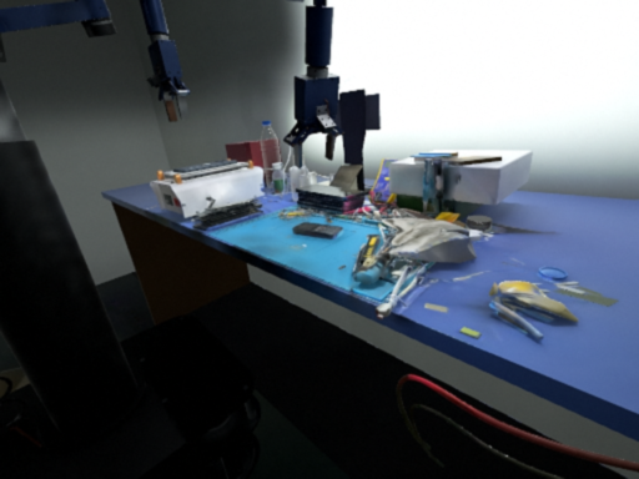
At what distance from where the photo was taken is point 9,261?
1.639ft

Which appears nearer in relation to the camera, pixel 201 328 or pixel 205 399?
pixel 205 399

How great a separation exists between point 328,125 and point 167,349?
30.34 inches

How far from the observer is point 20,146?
49.6cm

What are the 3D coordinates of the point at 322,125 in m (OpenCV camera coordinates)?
(0.006, -0.228, 0.605)

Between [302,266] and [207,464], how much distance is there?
537mm

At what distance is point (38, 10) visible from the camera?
31.71 inches

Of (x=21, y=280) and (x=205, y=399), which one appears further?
(x=205, y=399)

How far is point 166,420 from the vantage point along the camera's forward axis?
665 millimetres

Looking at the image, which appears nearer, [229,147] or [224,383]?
[224,383]

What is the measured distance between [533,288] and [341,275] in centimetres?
22.9

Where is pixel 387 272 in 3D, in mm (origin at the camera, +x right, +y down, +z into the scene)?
(92, 45, 410)

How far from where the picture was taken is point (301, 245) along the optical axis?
556 mm

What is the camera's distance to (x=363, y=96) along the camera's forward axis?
0.736m

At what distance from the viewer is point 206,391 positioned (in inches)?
28.79

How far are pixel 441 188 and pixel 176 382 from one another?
769 millimetres

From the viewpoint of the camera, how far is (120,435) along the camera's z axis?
642 mm
